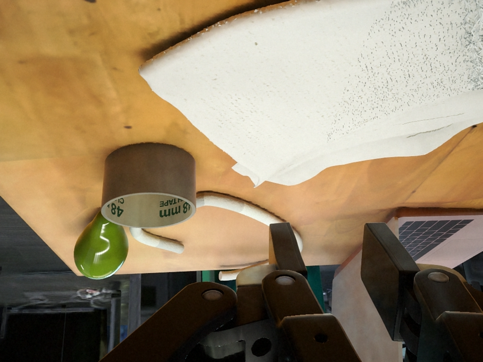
the tape roll located at column 154, row 180 forward distance from tips along the gripper's axis	25 cm
lateral gap from the fingertips to the tape roll located at column 154, row 180	Left: 10 cm
closest to claw, the white cord located at column 233, row 205 or the green fruit located at column 112, row 243	The white cord
